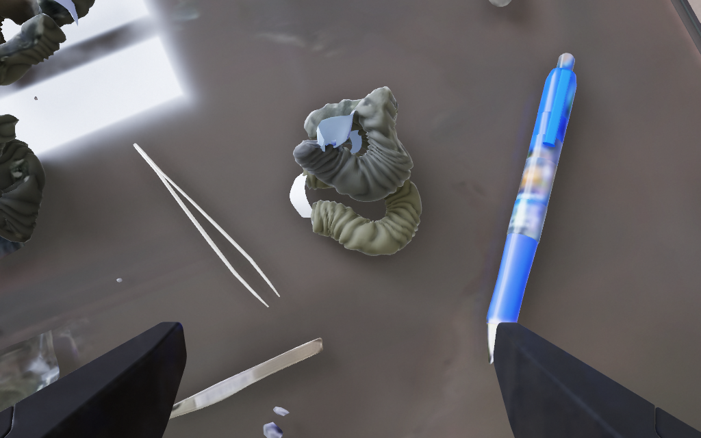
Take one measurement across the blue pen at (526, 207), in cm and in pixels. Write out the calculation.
Physical span: about 1.4 cm
Opposite edges: (514, 204), (546, 212)
Apparent span = sqrt((546 - 514)^2 + (212 - 204)^2) = 33 px
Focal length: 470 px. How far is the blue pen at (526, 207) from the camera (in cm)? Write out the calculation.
Distance = focal length * physical span / apparent span = 470 * 1.4 / 33 = 19.9 cm
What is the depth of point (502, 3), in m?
0.24
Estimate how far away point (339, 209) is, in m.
0.21
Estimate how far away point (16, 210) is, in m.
0.21
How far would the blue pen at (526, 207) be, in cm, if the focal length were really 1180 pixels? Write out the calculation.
Distance = focal length * physical span / apparent span = 1180 * 1.4 / 33 = 50.1 cm
